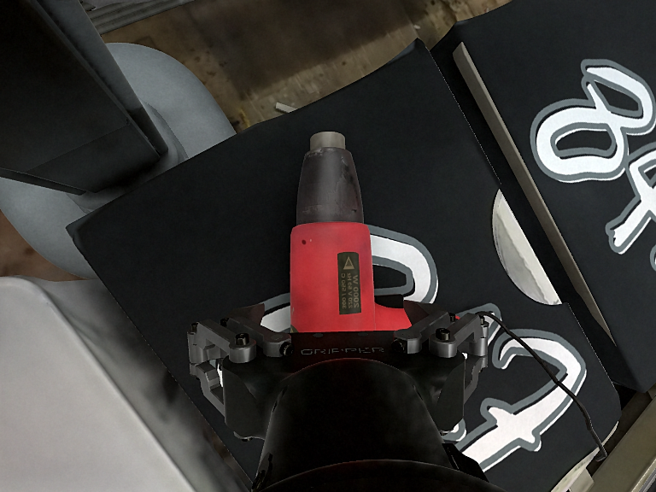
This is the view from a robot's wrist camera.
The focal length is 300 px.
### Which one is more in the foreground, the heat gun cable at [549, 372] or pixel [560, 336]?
heat gun cable at [549, 372]

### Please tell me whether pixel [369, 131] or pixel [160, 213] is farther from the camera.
pixel [369, 131]

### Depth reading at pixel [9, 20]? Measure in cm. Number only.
18.8

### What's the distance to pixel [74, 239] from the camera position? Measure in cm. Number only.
25.4

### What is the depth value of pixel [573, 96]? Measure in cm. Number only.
41.8

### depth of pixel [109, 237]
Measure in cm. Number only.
26.1

